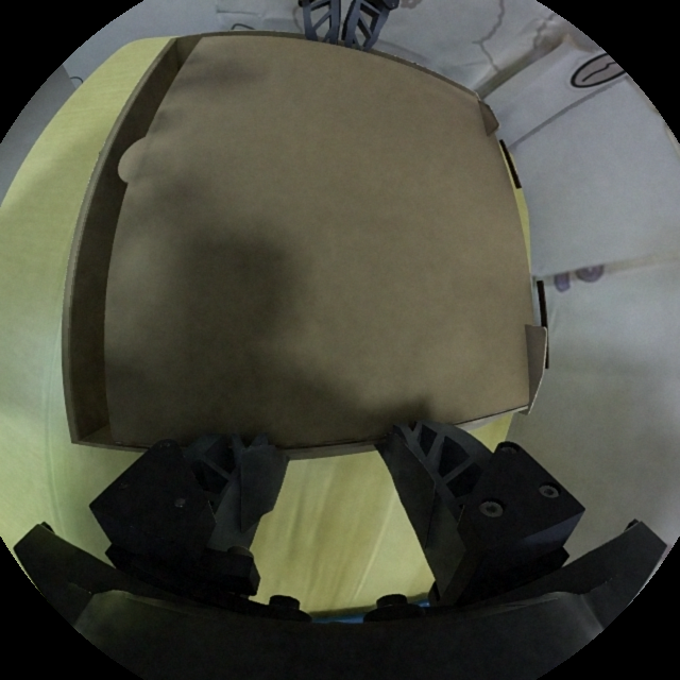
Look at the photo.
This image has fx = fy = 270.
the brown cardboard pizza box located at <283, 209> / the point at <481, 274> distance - 3.6 in
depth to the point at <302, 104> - 3.5 in
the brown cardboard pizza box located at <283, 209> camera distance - 3.4 in
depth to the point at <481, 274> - 4.4 in
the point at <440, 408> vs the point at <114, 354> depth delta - 1.4 in
